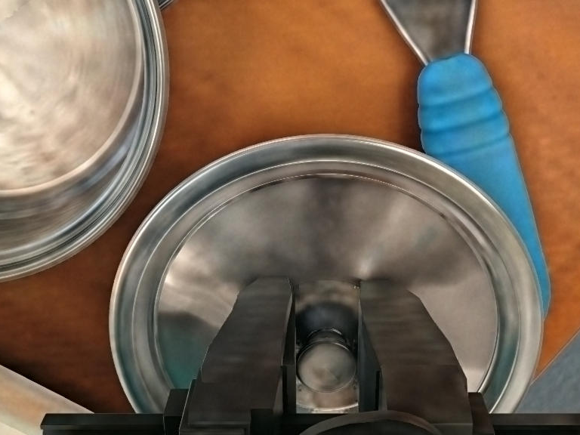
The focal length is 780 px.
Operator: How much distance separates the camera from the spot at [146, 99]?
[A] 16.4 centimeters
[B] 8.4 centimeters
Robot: [A]
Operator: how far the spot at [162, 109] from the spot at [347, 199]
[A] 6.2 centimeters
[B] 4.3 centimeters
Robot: [B]
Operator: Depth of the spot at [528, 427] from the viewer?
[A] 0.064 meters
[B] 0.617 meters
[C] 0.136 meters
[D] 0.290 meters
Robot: [C]
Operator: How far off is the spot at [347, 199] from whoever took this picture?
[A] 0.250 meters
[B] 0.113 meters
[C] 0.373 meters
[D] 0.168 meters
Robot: [D]
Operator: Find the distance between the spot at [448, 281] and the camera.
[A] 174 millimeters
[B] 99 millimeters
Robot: [A]
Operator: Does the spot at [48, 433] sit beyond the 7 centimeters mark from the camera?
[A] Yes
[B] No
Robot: [A]
